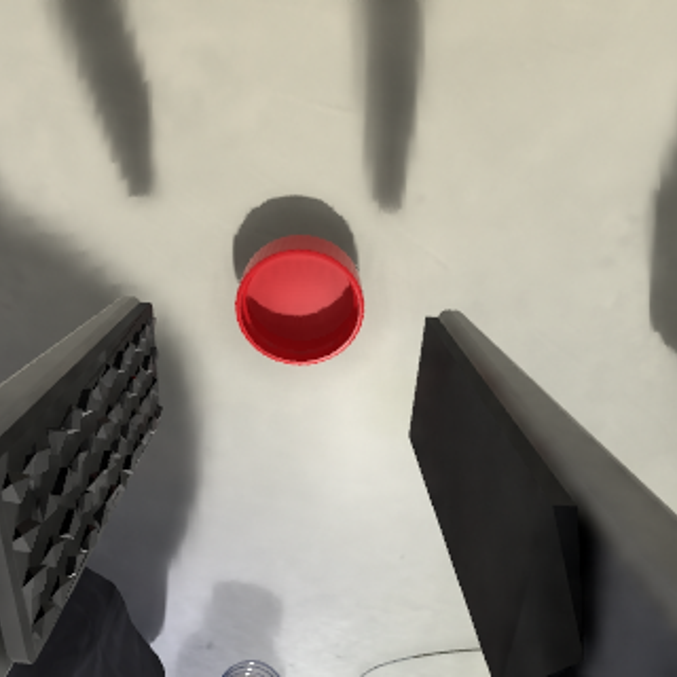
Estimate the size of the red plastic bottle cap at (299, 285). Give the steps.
True span ≈ 3.2 cm
Endpoints: (299, 235), (299, 366)
Span in the image = 366 − 235 = 131 px
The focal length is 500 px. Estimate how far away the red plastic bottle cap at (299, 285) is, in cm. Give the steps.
Depth = focal length × true span / span in the image = 500 × 3.2 / 131 = 12.2 cm
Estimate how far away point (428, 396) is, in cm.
8.2
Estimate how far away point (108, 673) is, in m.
0.157
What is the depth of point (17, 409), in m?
0.052
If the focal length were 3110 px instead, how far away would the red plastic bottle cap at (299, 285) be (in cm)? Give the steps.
Depth = focal length × true span / span in the image = 3110 × 3.2 / 131 = 76.0 cm
